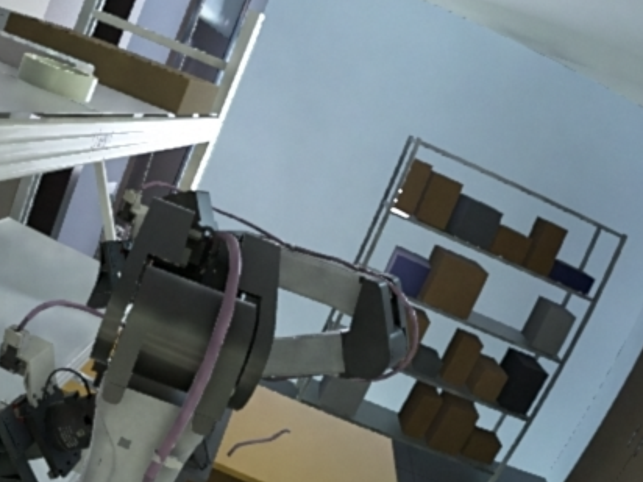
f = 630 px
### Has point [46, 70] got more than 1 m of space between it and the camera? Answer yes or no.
no

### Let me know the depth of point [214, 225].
0.923 m

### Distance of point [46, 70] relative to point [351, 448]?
1.932 m

